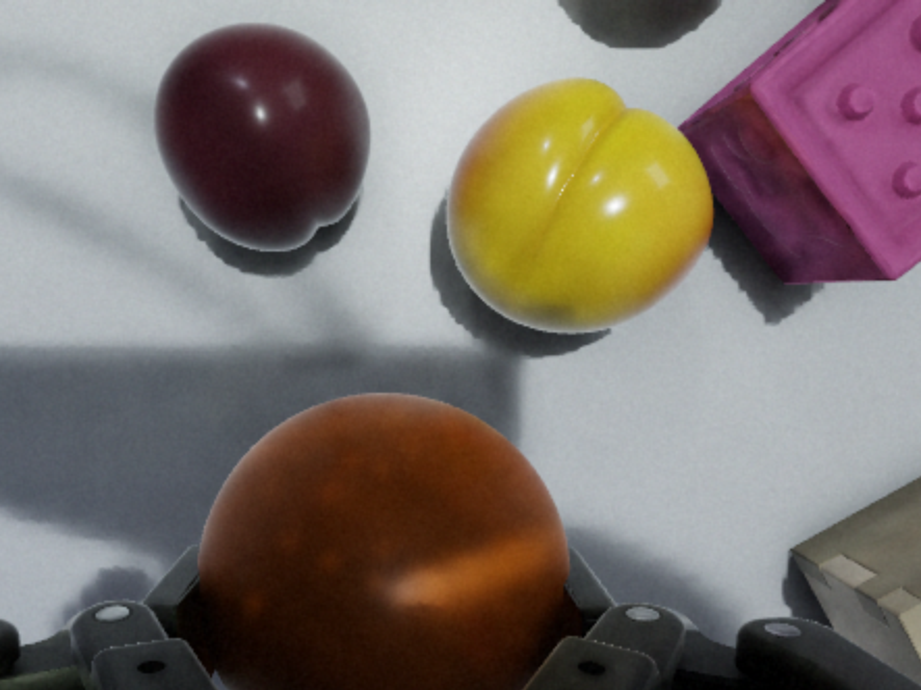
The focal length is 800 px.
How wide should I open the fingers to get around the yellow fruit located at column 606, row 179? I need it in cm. 5.8 centimeters
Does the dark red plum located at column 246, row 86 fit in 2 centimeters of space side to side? no
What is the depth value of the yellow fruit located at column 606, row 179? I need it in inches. 6.5 inches
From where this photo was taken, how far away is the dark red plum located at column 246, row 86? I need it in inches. 6.8 inches
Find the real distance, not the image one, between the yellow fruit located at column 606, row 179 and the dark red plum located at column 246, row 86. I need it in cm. 7.9 centimeters
